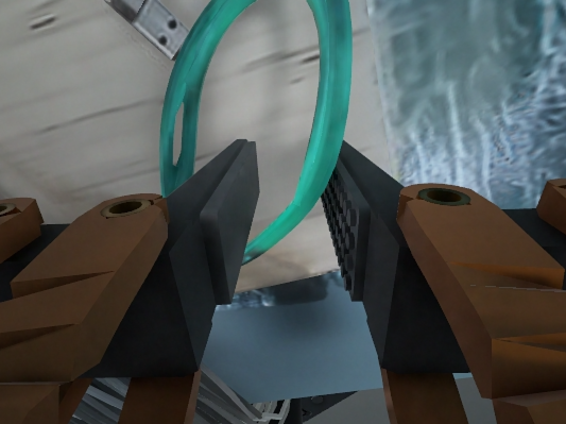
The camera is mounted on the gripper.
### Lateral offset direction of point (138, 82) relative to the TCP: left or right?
Left.

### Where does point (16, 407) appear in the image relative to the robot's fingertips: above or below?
Below.

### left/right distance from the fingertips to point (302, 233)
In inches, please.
0.3 in to the right.

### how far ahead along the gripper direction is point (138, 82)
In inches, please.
0.6 in.

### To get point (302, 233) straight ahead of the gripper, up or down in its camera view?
Down.

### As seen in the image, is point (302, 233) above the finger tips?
No.

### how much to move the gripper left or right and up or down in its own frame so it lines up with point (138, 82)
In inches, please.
2.3 in to the left, 1.1 in up.

